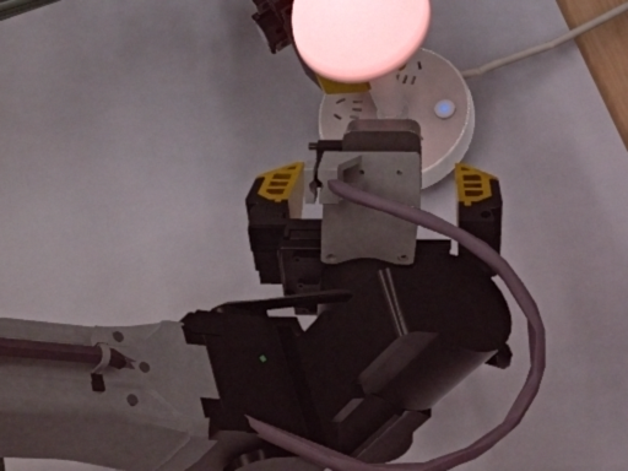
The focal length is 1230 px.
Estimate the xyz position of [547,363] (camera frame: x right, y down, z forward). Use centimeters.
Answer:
(15.8, 8.7, 83.4)

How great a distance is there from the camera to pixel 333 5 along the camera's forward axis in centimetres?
76.1

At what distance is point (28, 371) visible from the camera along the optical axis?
51.2cm

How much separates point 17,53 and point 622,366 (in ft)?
1.89

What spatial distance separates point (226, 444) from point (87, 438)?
2.61 inches

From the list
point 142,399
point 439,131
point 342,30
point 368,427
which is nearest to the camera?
point 142,399

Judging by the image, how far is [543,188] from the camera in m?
0.90

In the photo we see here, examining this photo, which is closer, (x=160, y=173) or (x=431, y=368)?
(x=431, y=368)

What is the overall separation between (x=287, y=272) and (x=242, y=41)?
14.19 inches

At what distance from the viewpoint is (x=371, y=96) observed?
921 millimetres

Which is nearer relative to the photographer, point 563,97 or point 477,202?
point 477,202

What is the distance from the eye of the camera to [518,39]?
0.97 meters

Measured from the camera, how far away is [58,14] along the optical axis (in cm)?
107.7

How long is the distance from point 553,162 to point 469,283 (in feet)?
1.09

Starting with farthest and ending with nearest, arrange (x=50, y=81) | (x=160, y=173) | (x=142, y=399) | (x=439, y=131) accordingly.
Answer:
(x=50, y=81), (x=160, y=173), (x=439, y=131), (x=142, y=399)

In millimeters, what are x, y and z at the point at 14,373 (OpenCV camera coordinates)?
(-123, 57, 506)

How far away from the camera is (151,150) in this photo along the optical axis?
0.99 meters

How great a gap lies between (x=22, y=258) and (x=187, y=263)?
13.5 cm

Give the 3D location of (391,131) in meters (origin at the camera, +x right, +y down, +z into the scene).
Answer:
(0.041, -0.055, 0.654)

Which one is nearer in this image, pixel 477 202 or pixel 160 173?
pixel 477 202

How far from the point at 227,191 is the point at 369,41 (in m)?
0.23

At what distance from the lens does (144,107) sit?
1.01m

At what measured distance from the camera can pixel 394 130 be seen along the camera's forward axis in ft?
2.15
